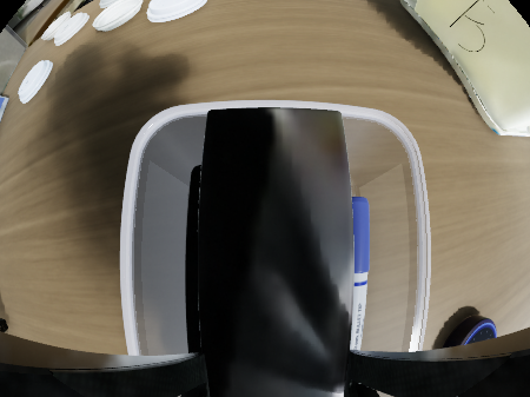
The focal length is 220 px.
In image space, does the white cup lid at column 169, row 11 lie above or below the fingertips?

above

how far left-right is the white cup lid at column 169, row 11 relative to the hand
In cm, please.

left: 11.7

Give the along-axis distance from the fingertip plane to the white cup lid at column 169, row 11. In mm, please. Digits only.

60

